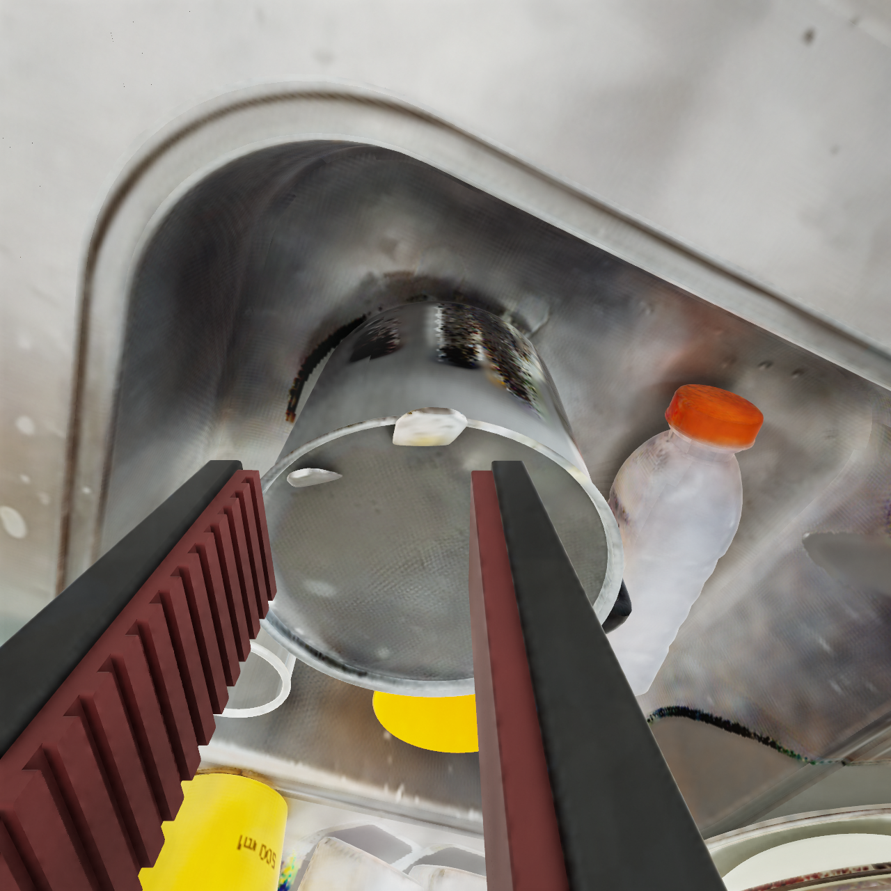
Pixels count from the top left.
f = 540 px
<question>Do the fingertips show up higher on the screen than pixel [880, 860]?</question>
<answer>yes</answer>
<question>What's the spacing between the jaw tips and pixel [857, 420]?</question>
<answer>33.5cm</answer>
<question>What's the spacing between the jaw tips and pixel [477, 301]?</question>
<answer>22.4cm</answer>
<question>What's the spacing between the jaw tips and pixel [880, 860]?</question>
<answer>32.7cm</answer>
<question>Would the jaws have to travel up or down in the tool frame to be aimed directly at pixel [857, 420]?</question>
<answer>down</answer>
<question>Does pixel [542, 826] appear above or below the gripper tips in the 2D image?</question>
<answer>below</answer>
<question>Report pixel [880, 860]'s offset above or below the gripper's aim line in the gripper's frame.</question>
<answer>23.2cm down</answer>
